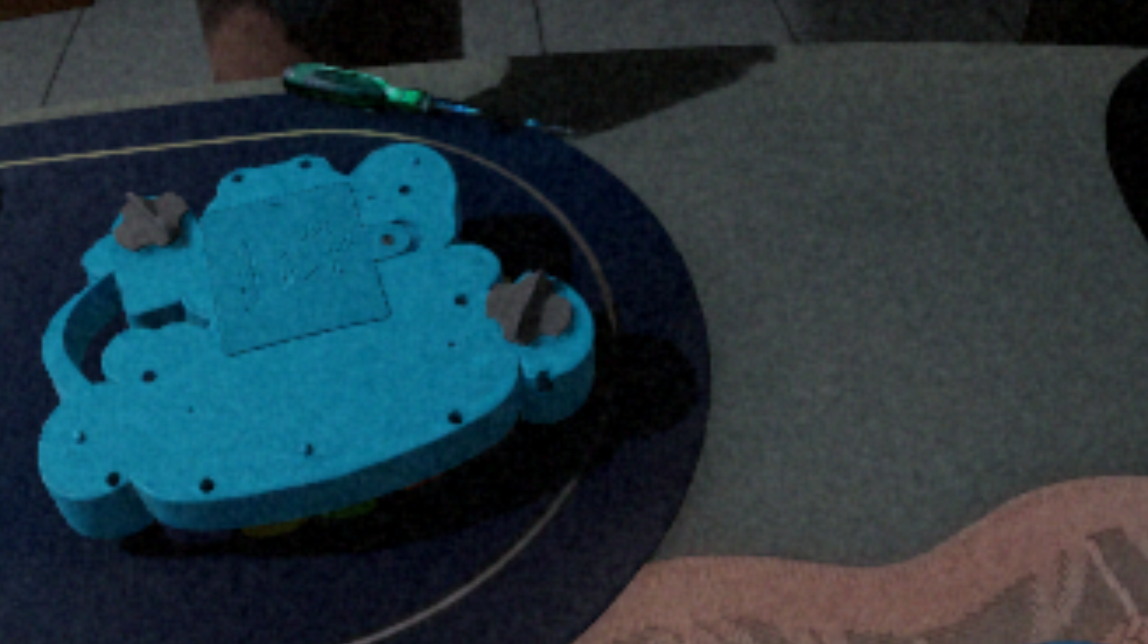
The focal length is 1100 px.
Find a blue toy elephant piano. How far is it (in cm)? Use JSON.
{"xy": [376, 379], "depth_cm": 31.0}
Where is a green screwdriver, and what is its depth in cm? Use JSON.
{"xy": [362, 89], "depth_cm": 43.9}
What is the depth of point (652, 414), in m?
0.351
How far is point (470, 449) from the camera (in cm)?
31.4
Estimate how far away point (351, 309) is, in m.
0.323
